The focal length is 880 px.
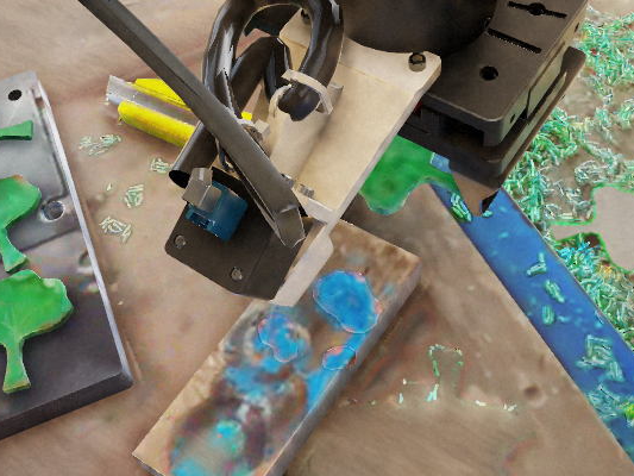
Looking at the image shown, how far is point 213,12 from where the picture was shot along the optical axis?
52.8cm

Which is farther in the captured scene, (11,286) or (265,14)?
(11,286)

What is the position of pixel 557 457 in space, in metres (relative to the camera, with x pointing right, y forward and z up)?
(0.101, 0.371, -0.092)

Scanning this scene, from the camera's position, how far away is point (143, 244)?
0.447 meters

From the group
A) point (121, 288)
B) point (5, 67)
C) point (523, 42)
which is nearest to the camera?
point (523, 42)

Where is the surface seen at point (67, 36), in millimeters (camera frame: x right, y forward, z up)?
(-151, 530, 122)

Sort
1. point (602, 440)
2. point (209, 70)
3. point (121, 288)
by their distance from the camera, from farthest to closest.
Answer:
point (121, 288) → point (602, 440) → point (209, 70)

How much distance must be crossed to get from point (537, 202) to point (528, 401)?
142 millimetres

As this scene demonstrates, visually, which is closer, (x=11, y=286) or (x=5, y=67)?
(x=11, y=286)

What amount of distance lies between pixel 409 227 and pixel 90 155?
18.0 centimetres

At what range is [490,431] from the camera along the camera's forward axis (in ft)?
1.245

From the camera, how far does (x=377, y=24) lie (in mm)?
264

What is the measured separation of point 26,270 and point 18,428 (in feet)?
0.243

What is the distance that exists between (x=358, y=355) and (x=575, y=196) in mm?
177

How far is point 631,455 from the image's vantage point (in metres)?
0.376

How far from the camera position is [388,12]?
25.8 cm

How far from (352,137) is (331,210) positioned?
0.076ft

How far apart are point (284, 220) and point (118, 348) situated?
21.1 cm

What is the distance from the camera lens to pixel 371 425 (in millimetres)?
386

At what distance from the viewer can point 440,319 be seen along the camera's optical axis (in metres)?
0.409

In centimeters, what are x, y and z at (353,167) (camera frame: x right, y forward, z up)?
(1.1, 26.8, 2.1)

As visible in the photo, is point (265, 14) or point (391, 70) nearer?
point (391, 70)

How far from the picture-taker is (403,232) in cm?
43.5
